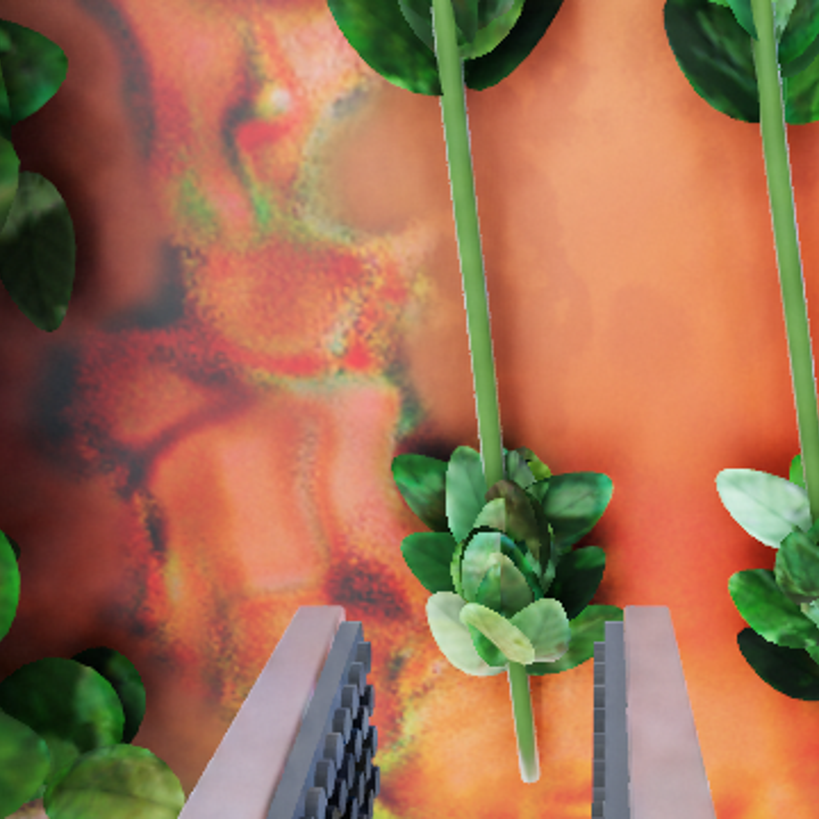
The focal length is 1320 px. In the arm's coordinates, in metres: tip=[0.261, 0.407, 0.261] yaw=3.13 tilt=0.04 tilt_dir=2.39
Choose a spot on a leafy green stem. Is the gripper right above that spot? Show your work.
Leafy green stem: at (483, 581)
Going straight down, the gripper lands at: (529, 226)
Gap right in the picture ≈ -0.012 m
Gap up in the picture ≈ -0.083 m
Picture right, in the arm's axes = (cos(yaw), sin(yaw)) = (cos(3.13), sin(3.13)) = (-1.000, 0.012)
Picture up, in the arm's axes = (-sin(yaw), cos(yaw)) = (-0.012, -1.000)
Move = gap right · picture right + gap up · picture up = -0.012 · (-1.000, 0.012) + (-0.083) · (-0.012, -1.000) = (0.013, 0.083) m
Goal = tip + move = (0.261, 0.407) + (0.013, 0.083) = (0.274, 0.490) m
Distance to move = √(0.013² + 0.083²) = 0.084 m
Lined up (within 0.02 m)? 0.084 ≥ 0.02, so no
